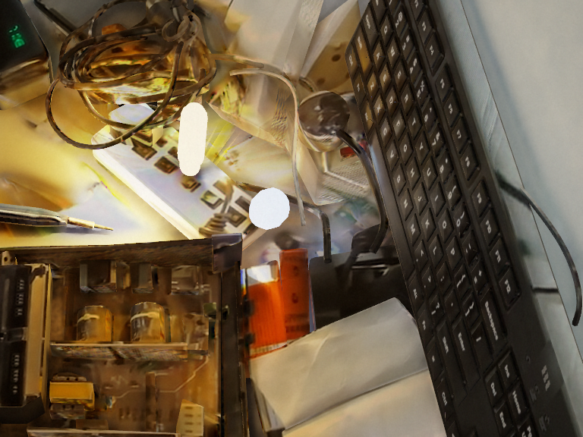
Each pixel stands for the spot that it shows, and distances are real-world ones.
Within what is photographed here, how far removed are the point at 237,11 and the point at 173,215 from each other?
0.16 m

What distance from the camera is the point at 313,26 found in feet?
3.23

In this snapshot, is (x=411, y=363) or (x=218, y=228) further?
(x=218, y=228)

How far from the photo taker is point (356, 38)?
36.98 inches

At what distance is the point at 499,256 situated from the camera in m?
0.74

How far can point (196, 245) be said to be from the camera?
0.91 m

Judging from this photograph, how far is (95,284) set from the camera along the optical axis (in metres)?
0.91

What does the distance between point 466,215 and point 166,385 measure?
0.767ft

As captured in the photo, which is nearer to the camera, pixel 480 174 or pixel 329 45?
pixel 480 174

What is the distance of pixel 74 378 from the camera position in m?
0.87

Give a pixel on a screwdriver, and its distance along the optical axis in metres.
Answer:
[6, 211], 0.955 metres

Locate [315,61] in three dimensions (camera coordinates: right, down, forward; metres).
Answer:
(0.017, -0.112, 0.987)

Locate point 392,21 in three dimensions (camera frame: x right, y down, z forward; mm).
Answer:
(65, -126, 884)

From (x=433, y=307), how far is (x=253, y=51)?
258 millimetres

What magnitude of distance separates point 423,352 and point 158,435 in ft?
0.56

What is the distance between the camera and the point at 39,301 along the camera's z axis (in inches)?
34.58

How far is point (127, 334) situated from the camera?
0.90 m

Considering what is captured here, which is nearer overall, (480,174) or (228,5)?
(480,174)
